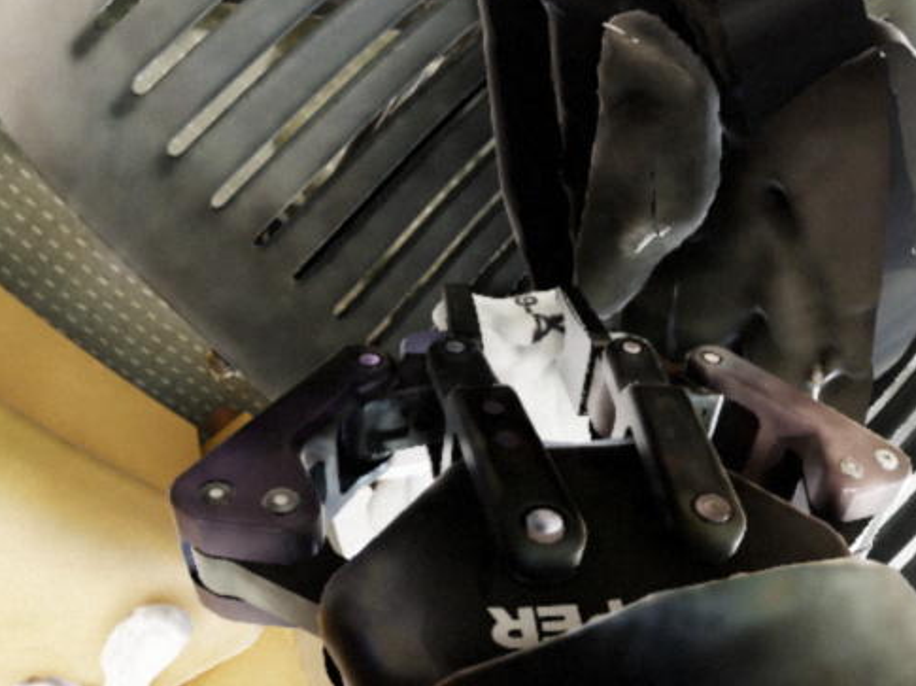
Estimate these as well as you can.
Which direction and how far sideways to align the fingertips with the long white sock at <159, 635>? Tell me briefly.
It comes to 22 cm to the left.

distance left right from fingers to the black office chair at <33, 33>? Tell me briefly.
About 15 cm to the left.

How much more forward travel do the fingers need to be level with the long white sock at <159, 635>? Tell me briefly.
Approximately 8 cm.

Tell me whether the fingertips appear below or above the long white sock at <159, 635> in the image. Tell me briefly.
The fingertips appear above the long white sock at <159, 635> in the image.

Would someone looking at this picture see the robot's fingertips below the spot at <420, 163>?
Yes.

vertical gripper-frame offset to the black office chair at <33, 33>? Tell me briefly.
Just 9 cm up.

